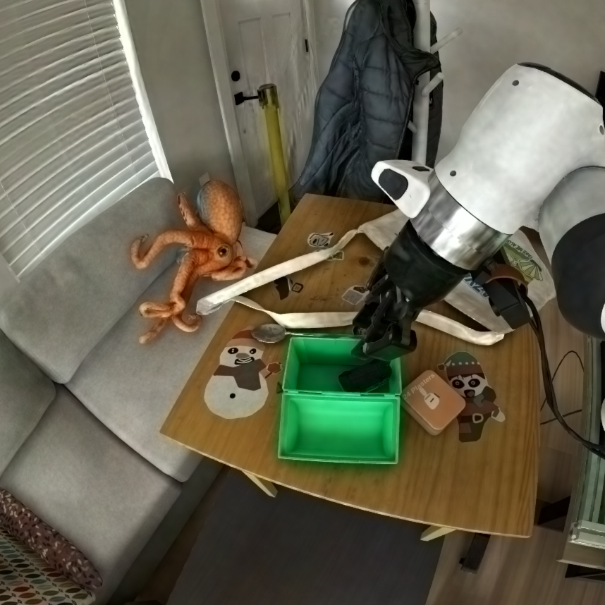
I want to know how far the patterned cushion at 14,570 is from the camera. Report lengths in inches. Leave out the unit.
20.9
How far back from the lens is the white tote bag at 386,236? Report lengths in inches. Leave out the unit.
25.2
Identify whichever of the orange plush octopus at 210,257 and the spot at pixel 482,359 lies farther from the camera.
orange plush octopus at 210,257
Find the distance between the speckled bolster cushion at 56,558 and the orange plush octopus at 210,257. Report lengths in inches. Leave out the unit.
45.2
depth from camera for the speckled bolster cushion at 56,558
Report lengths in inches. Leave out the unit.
25.5
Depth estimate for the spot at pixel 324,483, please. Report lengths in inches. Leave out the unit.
14.9
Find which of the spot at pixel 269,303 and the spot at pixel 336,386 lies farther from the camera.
spot at pixel 269,303
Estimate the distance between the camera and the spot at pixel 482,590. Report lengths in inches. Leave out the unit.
33.7
